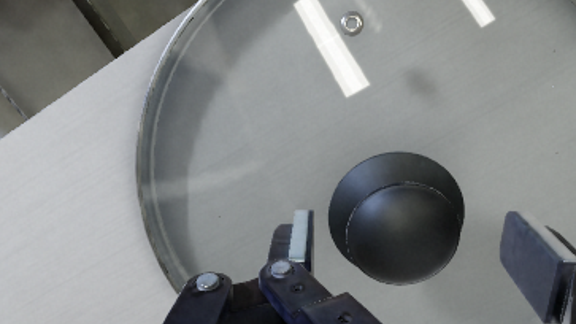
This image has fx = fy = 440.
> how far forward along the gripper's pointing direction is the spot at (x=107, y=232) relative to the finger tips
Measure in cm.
5.9cm.
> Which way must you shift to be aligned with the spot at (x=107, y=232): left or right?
Left, no doubt.
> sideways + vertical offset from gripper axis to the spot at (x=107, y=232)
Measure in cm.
You'd move 14.7cm to the left and 3.5cm down.
